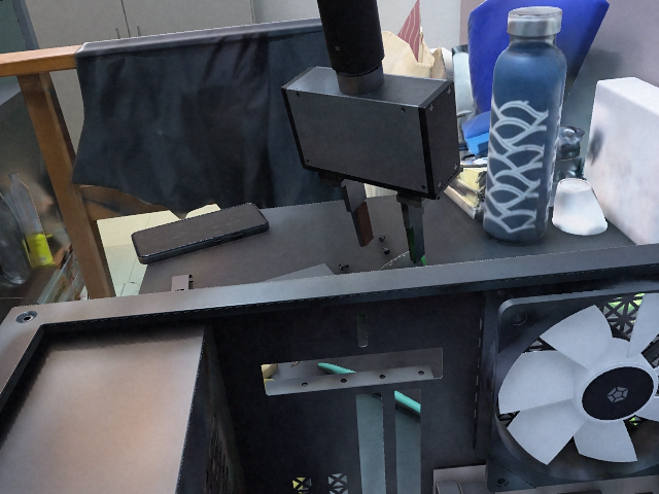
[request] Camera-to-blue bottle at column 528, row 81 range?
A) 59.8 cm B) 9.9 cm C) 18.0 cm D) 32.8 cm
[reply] A
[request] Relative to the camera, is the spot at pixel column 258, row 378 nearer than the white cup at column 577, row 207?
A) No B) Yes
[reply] B
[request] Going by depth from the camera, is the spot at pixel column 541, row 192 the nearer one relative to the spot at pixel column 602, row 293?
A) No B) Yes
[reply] A
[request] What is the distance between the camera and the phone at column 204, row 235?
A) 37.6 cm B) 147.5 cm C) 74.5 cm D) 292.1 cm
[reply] C
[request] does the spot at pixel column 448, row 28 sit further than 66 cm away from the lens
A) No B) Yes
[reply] B
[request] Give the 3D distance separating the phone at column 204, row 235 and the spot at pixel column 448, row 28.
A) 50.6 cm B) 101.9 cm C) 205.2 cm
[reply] B
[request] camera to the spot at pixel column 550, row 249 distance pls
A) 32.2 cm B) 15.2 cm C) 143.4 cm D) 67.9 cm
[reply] D
